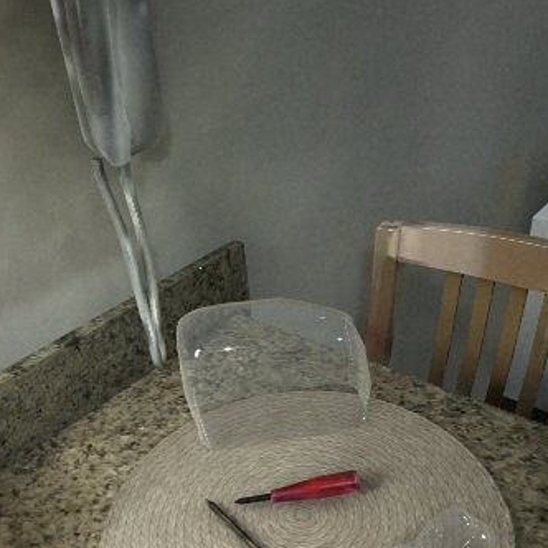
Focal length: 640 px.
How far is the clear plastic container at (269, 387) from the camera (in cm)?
65.0
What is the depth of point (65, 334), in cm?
73.0
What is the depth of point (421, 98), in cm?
119.6
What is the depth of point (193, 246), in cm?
84.8
